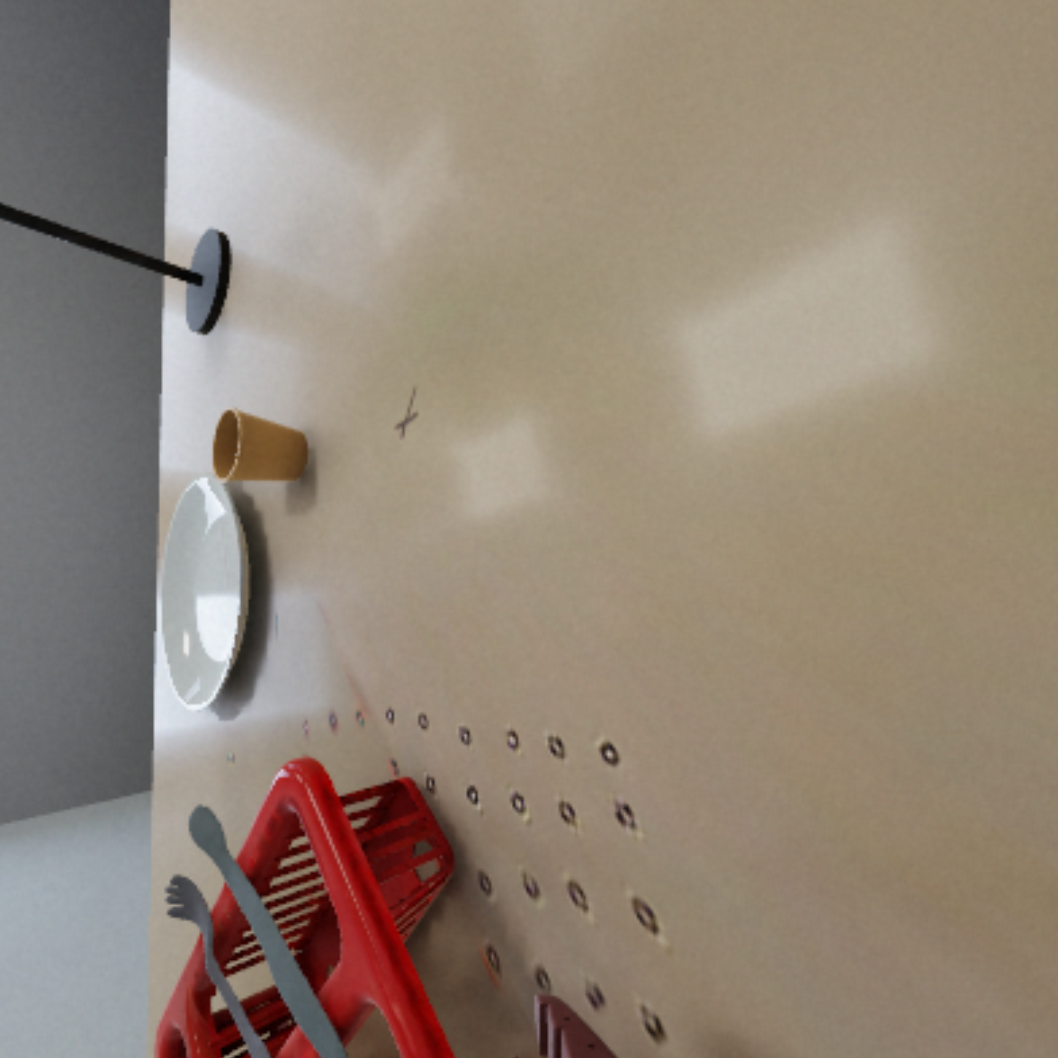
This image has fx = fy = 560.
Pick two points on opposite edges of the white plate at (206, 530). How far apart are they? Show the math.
Real size: about 19.2 cm
Edge pixels: (203, 475), (203, 709)
Size in the image = 709 - 475 = 234 px
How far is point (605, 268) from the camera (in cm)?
21.8
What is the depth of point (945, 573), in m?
0.14
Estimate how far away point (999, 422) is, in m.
0.13
